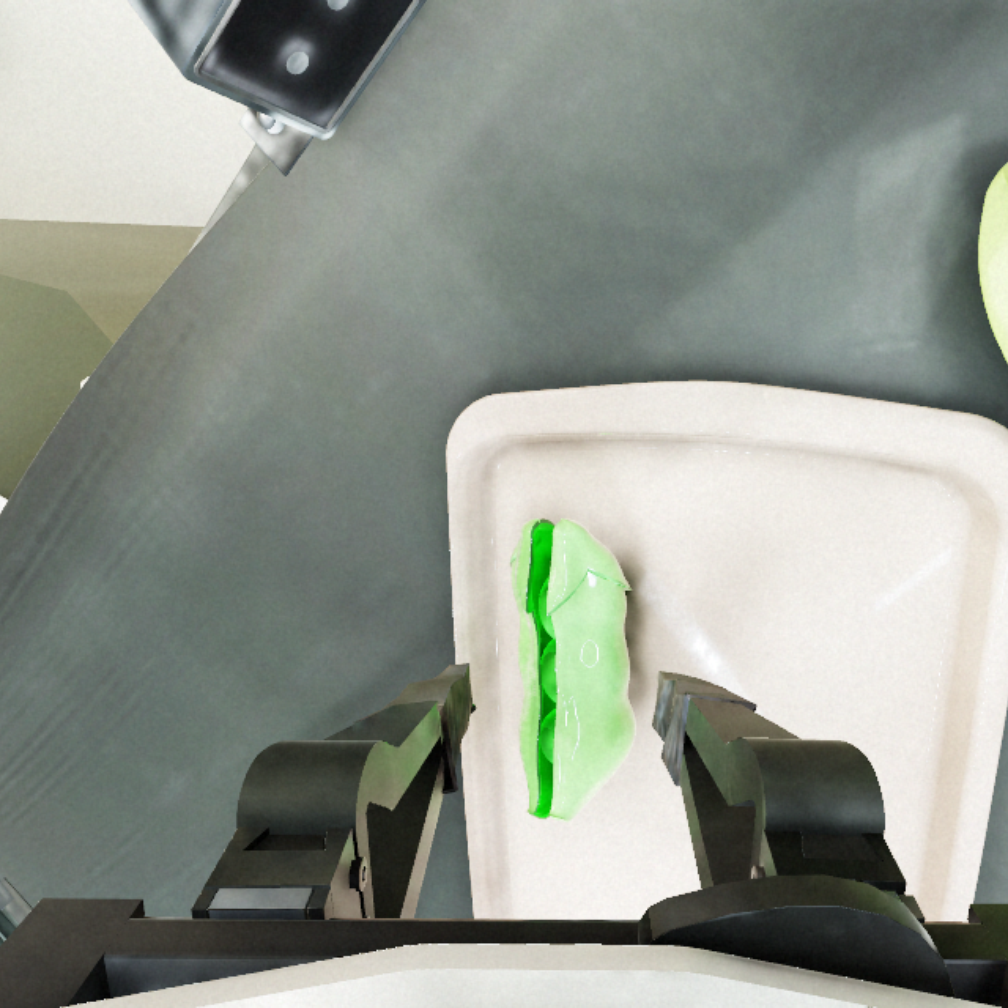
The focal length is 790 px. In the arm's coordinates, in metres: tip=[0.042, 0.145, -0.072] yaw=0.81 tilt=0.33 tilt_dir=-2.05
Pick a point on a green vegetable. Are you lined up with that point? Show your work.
Green vegetable: at (589, 718)
Going straight down, the gripper lands at: (573, 667)
Error right in the image ≈ 0.004 m
Error up in the image ≈ -0.016 m
Image right, in the arm's axes = (cos(yaw), sin(yaw)) = (cos(0.81), sin(0.81)) = (0.689, 0.724)
Image up, in the arm's axes = (-sin(yaw), cos(yaw)) = (-0.724, 0.689)
Move = error right × image right + error up × image up = 0.004 × (0.689, 0.724) + (-0.016) × (-0.724, 0.689) = (0.014, -0.008) m
Target = tip + move = (0.042, 0.145) + (0.014, -0.008) = (0.056, 0.137) m
Distance to move = √(0.014² + (-0.008)²) = 0.016 m
Lined up (within 0.02 m)? 0.016 < 0.02, so yes
